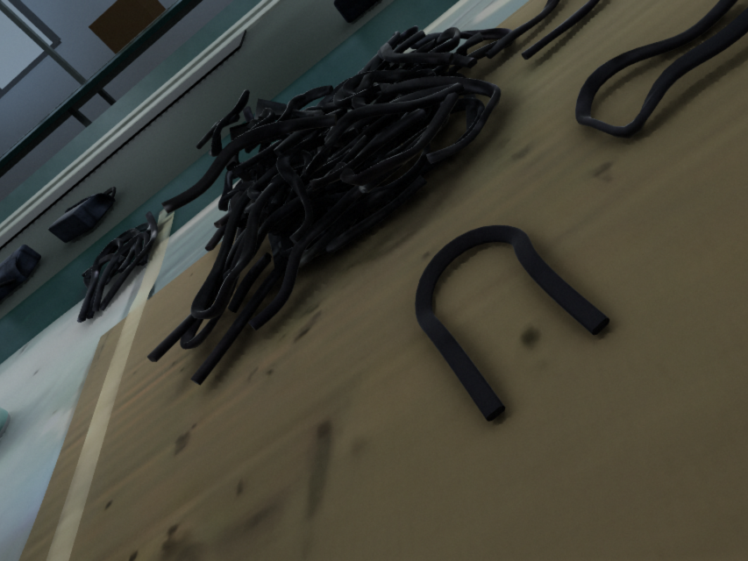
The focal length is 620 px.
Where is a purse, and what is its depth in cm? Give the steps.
Position in the image: (70, 222)
Edge pixels: (53, 234), (114, 198)
Apparent size = √((114 − 53)² + (234 − 198)²) = 71 px
Physical size ≈ 5.3 cm
Depth = focal length × physical size ÷ apparent size = 620 × 5.3 ÷ 71 = 46.3 cm
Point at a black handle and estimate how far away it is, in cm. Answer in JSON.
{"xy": [529, 260], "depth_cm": 12.0}
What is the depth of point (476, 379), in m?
0.110
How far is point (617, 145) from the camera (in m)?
0.139
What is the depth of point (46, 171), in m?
1.094
